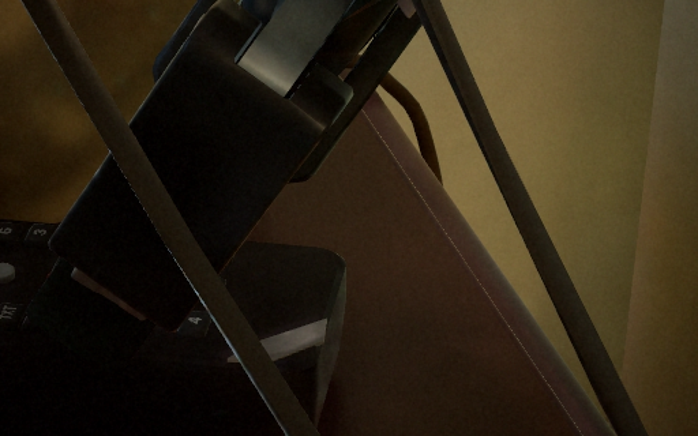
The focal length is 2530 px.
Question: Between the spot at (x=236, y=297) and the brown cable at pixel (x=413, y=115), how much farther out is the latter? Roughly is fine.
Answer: 17 centimetres

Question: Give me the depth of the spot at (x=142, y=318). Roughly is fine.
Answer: 46 centimetres

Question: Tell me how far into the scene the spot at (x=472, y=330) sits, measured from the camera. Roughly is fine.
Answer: 58 centimetres

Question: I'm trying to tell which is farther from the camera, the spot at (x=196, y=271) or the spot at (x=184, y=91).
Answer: The spot at (x=184, y=91)

